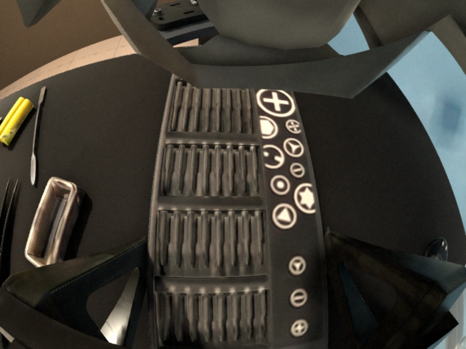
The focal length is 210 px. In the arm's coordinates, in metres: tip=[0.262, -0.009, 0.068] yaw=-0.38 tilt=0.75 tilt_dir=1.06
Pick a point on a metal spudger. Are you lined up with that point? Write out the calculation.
Metal spudger: pixel (33, 171)
Spot straight below the gripper: (235, 249)
Offset right in the picture ≈ -0.163 m
Offset up in the picture ≈ 0.042 m
Picture right, in the arm's axes = (cos(yaw), sin(yaw)) = (cos(-0.38), sin(-0.38)) = (0.929, -0.371)
Picture up, in the arm's axes = (-sin(yaw), cos(yaw)) = (0.371, 0.929)
Move = offset right × picture right + offset up × picture up = -0.163 × (0.929, -0.371) + 0.042 × (0.371, 0.929) = (-0.136, 0.099) m
New position = tip + move = (0.262, -0.009) + (-0.136, 0.099) = (0.126, 0.090) m
Length of the move = √((-0.136)² + 0.099²) = 0.168 m
Lined up (within 0.02 m)? 0.168 ≥ 0.02, so no
